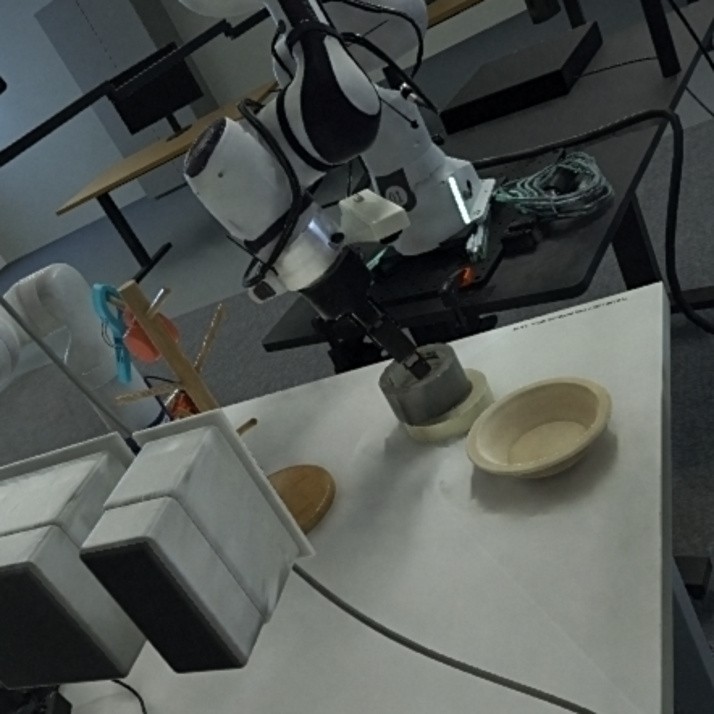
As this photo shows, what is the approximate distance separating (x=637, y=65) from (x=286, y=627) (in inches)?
58.28

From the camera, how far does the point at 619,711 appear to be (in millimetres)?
627

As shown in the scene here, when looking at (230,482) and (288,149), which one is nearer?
(230,482)

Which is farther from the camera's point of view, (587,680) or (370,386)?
(370,386)

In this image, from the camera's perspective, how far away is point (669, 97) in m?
1.632

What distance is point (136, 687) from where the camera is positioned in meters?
0.904

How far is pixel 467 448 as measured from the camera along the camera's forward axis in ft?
3.070

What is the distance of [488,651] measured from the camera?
0.730m

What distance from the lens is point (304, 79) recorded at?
886mm

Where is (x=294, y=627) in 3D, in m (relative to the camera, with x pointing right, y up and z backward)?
(-0.065, -0.284, -0.871)

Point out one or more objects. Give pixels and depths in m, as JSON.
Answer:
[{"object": "flat black box", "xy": [480, 105], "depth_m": 2.022}, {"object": "wooden mug tree stand", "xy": [157, 327], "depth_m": 0.949}, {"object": "tape roll", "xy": [422, 432], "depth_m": 1.049}, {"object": "beige bowl", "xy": [533, 419], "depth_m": 0.979}]

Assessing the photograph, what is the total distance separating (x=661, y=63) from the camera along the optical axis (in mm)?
1705

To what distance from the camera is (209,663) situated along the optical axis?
437 mm

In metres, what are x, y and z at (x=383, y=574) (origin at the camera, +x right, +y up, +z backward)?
(0.028, -0.228, -0.880)

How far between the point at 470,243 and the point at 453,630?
2.475 feet

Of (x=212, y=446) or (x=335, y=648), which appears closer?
(x=212, y=446)

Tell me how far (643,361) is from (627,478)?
0.656 ft

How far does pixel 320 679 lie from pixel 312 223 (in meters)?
0.459
